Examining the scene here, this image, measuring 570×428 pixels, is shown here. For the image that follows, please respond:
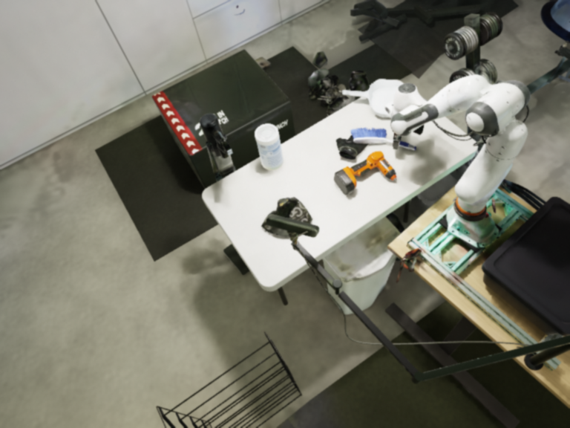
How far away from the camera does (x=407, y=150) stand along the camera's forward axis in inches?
78.80

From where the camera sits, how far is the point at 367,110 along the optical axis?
2.15 meters

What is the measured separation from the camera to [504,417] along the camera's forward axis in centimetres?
207.5

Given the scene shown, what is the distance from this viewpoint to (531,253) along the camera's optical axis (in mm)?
1637

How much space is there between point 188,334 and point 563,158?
2.77 m

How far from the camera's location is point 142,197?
309.3cm

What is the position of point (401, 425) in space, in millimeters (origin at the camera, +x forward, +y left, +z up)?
(2184, -603, -1097)

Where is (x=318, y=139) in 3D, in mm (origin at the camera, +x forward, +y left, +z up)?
(2091, -168, 371)

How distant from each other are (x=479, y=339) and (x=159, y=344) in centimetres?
185.7

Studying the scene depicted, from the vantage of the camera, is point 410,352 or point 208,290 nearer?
point 410,352

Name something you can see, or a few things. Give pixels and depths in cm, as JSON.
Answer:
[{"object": "orange drill", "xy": [377, 160], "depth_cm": 191.5}, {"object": "wipes canister", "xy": [275, 157], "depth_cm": 194.8}, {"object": "stacked weight plates", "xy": [456, 41], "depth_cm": 204.0}, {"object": "vacuum cleaner", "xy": [214, 137], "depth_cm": 178.7}]

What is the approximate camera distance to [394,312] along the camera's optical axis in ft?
7.87

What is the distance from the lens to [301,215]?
72.75 inches

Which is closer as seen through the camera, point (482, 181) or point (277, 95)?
point (482, 181)

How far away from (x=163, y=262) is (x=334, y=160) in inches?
56.72

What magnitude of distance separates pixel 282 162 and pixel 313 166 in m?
0.15

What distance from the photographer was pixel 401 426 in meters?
2.18

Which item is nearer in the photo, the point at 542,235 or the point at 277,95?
the point at 542,235
